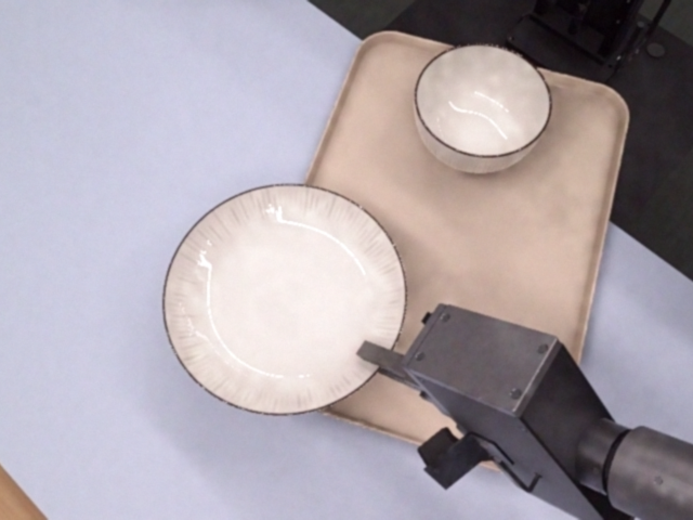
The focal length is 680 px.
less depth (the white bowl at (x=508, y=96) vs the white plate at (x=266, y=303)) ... white plate
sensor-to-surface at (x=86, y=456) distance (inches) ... 21.0
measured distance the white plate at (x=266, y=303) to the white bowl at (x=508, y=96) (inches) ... 11.8
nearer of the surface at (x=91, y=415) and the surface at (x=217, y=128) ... surface at (x=91, y=415)
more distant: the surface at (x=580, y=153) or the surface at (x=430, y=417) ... surface at (x=580, y=153)
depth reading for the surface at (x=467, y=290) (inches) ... 22.8
